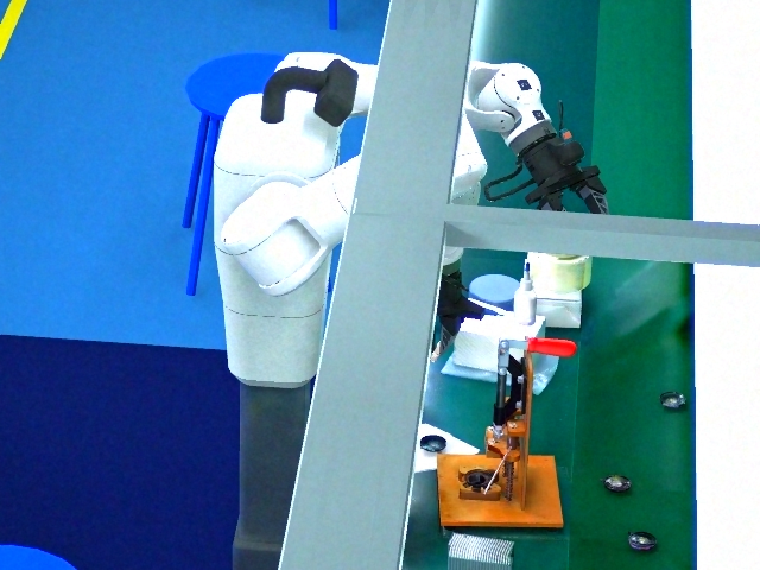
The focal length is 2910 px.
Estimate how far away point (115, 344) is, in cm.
620.1
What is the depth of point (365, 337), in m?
2.47
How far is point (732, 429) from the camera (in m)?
3.68
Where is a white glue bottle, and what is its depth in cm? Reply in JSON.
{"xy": [529, 296], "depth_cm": 475.2}
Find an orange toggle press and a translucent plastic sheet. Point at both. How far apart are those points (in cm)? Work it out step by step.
Orange toggle press: at (533, 476), depth ≈ 448.7 cm
Translucent plastic sheet: at (492, 375), depth ≈ 476.8 cm
Gap in the image plane ≈ 15.6 cm
Depth gap = 476.8 − 448.7 = 28.1 cm
Distance = √(gap in the image plane² + depth gap²) = √(15.6² + 28.1²) = 32.1 cm
